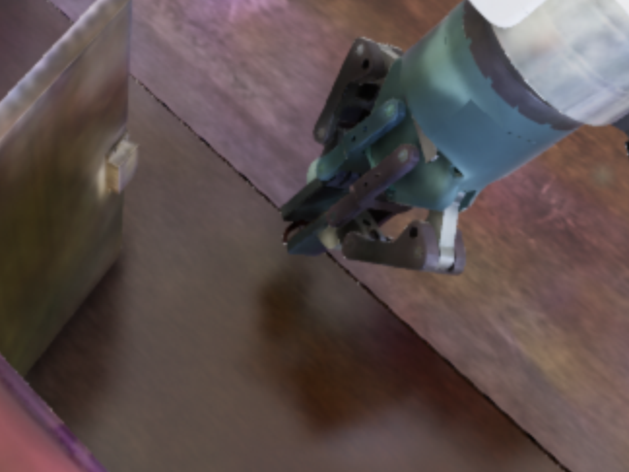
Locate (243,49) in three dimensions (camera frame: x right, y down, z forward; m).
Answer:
(-0.048, -0.126, 0.677)

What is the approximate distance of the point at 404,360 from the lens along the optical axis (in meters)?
0.589

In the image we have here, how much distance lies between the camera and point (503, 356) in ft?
1.982

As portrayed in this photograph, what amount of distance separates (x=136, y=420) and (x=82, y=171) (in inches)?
6.38

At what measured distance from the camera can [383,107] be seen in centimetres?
48.8

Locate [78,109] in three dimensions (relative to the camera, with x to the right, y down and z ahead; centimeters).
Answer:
(-9.5, -5.1, 39.9)

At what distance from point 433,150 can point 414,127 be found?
0.91 inches

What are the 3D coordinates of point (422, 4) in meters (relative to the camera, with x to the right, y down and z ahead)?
(0.077, -0.166, 0.732)

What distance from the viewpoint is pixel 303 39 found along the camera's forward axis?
2.271 feet

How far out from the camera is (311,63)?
684 millimetres

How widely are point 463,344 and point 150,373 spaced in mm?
184

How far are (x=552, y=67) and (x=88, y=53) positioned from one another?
17.8 cm

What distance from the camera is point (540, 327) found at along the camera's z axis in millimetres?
620

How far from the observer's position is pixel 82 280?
539 mm

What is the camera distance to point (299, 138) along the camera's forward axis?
0.650 m

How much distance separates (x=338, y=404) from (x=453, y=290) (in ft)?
0.348

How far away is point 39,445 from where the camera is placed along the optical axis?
276 mm
